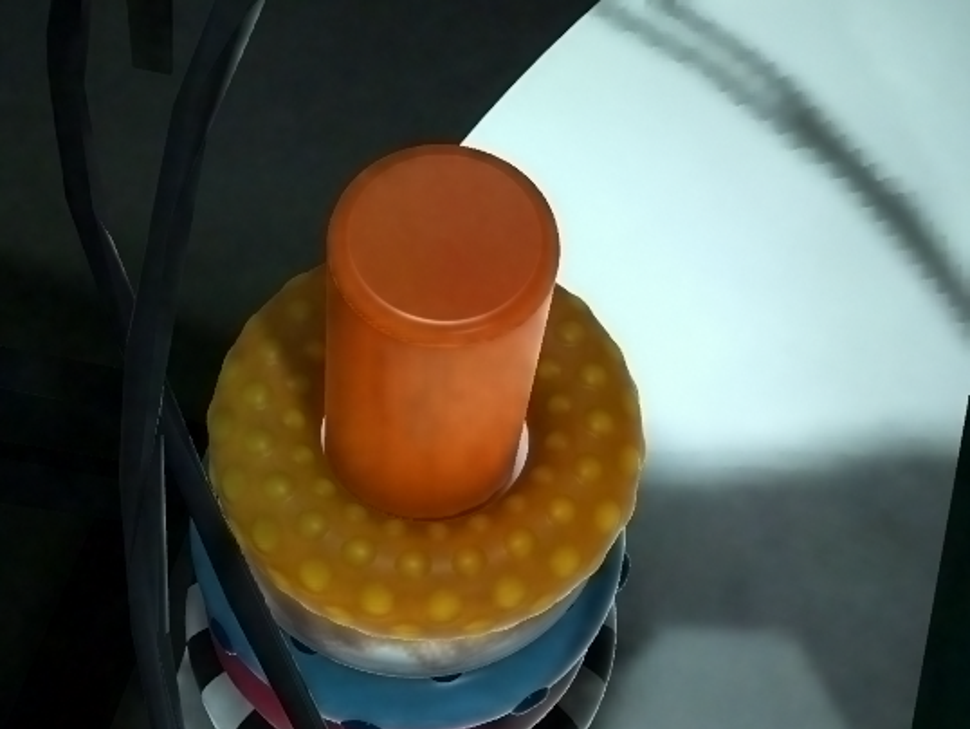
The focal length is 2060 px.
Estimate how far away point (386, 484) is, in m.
0.391
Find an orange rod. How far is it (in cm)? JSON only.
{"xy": [430, 302], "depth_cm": 33.7}
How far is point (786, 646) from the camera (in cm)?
51.1
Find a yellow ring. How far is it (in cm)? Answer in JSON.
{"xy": [260, 426], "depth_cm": 40.4}
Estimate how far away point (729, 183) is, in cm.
56.7
